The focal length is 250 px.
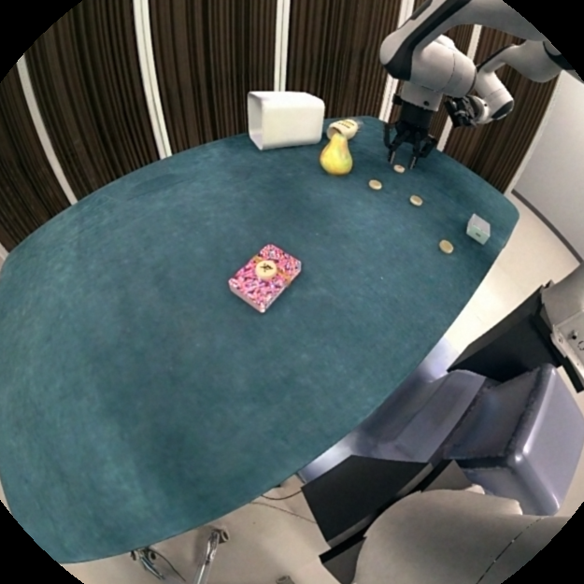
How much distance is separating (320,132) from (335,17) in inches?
26.48

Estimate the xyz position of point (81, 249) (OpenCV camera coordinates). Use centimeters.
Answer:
(-39.6, -7.9, 34.3)

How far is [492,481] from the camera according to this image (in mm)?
194

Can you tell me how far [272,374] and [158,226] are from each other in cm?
31.6

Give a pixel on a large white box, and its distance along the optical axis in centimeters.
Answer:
(299, 116), 48.6 centimeters

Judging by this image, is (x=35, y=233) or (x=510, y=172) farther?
(x=510, y=172)

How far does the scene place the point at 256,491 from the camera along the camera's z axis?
0.598ft

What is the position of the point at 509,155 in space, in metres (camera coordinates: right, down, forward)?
(1.188, -0.744, 0.826)

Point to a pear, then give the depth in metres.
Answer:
(330,161), 0.453 metres

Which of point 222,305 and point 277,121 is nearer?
point 222,305

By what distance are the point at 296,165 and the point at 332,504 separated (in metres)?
0.63

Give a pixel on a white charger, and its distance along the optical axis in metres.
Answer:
(478, 231), 0.390 metres

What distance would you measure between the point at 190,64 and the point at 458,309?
1059mm

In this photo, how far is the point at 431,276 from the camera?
1.121 feet

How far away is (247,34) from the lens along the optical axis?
0.54 meters

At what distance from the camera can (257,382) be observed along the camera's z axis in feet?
0.81

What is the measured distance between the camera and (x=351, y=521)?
0.17 meters

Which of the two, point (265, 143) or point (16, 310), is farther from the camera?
point (265, 143)

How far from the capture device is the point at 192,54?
527 millimetres

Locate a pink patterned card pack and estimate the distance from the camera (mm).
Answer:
(260, 290), 293 mm

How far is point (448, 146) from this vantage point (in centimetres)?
106.1
